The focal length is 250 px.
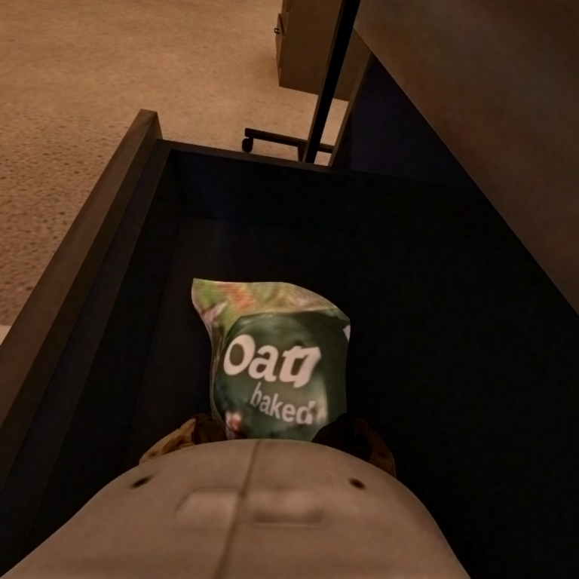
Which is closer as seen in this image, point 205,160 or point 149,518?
point 149,518

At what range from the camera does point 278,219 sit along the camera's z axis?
0.37 m

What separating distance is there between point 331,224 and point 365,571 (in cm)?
38.5

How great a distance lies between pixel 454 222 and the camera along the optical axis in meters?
0.40

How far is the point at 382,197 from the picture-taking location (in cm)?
35.4

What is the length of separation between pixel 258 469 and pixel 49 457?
5.40 inches

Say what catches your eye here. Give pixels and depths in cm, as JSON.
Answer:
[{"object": "laptop table", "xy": [347, 11], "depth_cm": 63.9}]

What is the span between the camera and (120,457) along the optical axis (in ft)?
0.64

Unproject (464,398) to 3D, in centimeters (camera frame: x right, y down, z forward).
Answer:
(19.8, 12.3, 28.8)

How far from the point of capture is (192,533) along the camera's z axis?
1.46 inches

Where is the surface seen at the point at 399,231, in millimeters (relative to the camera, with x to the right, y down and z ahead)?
(178, -94, 410)

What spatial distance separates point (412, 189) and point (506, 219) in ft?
0.95

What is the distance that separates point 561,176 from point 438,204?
0.33 meters

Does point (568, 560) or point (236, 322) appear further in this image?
point (568, 560)

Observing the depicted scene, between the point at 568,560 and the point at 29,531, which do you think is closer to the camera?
the point at 29,531

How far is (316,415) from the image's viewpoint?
0.14m

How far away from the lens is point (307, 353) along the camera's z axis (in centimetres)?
15.4

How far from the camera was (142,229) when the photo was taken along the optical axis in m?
0.21
